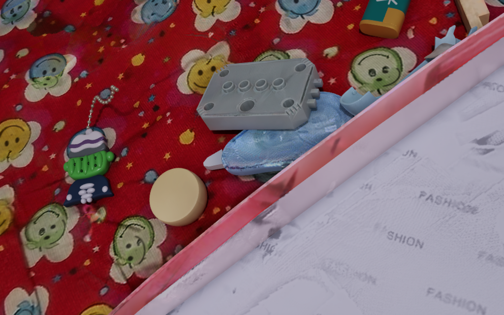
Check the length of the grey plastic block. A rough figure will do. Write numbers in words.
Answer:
seven centimetres
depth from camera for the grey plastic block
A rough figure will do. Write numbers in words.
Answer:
twenty-eight centimetres
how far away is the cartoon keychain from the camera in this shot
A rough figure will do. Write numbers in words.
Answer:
thirty centimetres
